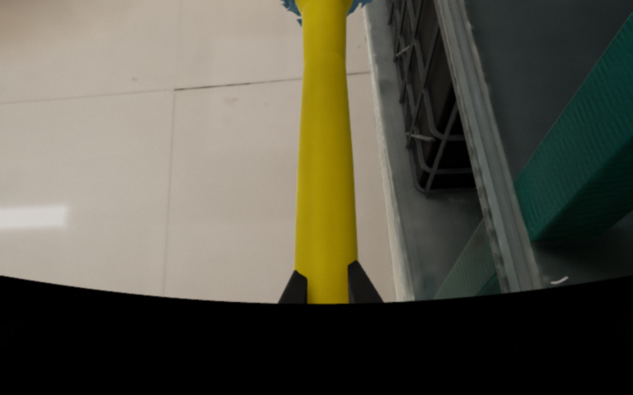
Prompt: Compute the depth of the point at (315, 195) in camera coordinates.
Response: Its depth is about 14.0 cm.

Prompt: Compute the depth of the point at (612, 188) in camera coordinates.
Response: Its depth is about 26.9 cm.

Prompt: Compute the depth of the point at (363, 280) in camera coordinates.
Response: Its depth is about 12.3 cm.

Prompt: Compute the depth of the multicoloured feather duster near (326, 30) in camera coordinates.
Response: Its depth is about 17.1 cm.

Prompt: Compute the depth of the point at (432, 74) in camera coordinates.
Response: Its depth is about 71.0 cm.

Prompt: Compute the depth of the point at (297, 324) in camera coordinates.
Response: Its depth is about 2.0 cm.

